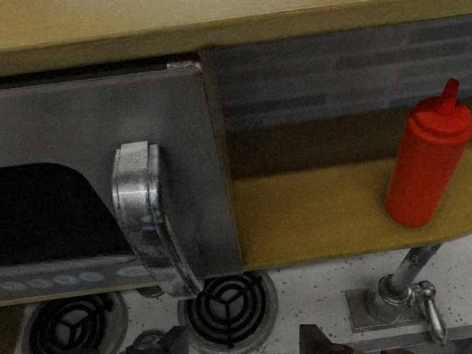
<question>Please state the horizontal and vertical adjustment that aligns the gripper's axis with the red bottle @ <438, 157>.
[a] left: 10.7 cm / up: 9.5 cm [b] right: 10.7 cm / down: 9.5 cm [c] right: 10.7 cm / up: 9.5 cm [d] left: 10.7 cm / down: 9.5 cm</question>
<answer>[c] right: 10.7 cm / up: 9.5 cm</answer>
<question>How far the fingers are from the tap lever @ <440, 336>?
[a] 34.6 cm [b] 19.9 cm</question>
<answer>[a] 34.6 cm</answer>
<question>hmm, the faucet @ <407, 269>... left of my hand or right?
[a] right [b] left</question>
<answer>[a] right</answer>
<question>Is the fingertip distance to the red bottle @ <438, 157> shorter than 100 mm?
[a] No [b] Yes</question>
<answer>[a] No</answer>
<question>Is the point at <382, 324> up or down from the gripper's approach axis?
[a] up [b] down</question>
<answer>[b] down</answer>
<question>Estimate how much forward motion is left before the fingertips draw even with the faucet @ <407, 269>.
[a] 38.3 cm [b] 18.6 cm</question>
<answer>[b] 18.6 cm</answer>
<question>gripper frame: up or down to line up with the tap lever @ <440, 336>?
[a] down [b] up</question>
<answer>[a] down</answer>
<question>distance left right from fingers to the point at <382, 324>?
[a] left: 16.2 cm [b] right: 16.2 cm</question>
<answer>[b] right: 16.2 cm</answer>
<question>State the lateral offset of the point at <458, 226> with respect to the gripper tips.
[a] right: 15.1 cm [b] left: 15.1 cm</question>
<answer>[a] right: 15.1 cm</answer>
